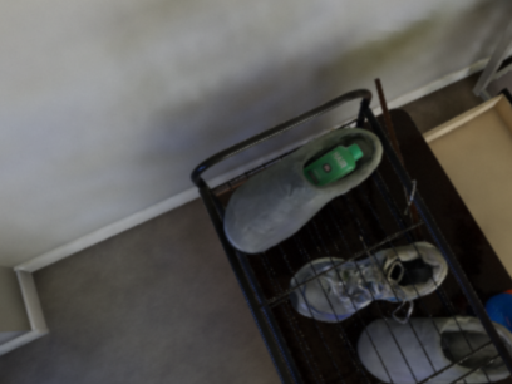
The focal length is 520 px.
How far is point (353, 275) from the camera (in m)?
0.852
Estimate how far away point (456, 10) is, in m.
1.482
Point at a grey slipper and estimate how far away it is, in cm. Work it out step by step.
Pixel: (266, 192)
Edge pixels: (226, 240), (370, 131)
Size in the image = sqrt((370 - 226)^2 + (240 - 131)^2) = 181 px
Physical size ≈ 26.7 cm
Distance = focal length * physical size / size in the image = 520 * 26.7 / 181 = 76.7 cm
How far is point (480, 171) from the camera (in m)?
1.266
